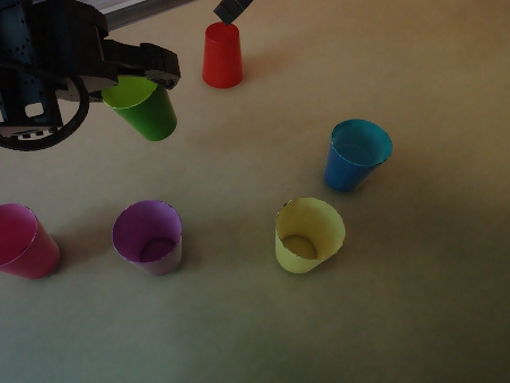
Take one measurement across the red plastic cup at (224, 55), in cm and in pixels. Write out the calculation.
True size ≈ 6.3 cm
Edge pixels: (203, 55), (241, 55)
Apparent size = 241 - 203 = 38 px
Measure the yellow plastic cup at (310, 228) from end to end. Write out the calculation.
True size ≈ 8.5 cm
Edge pixels: (310, 196), (310, 270)
Apparent size = 270 - 196 = 74 px
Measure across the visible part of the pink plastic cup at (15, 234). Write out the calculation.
True size ≈ 7.6 cm
Edge pixels: (5, 273), (23, 205)
Apparent size = √((23 - 5)² + (273 - 205)²) = 70 px
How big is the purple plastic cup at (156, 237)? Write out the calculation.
True size ≈ 8.6 cm
Edge pixels: (119, 214), (181, 253)
Apparent size = √((181 - 119)² + (253 - 214)²) = 73 px
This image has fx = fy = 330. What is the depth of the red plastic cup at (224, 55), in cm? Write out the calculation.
Distance from the camera = focal length · true size / apparent size = 330 · 6.3 / 38 = 54.7 cm
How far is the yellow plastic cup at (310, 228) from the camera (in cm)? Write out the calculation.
Distance from the camera = focal length · true size / apparent size = 330 · 8.5 / 74 = 37.9 cm
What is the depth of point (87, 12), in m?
0.250
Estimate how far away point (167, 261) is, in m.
0.369
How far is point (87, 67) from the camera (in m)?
0.248
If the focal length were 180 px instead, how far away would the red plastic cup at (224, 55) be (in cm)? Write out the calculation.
Distance from the camera = focal length · true size / apparent size = 180 · 6.3 / 38 = 29.8 cm
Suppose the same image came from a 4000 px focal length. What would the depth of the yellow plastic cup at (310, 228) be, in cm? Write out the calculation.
Distance from the camera = focal length · true size / apparent size = 4000 · 8.5 / 74 = 459.5 cm
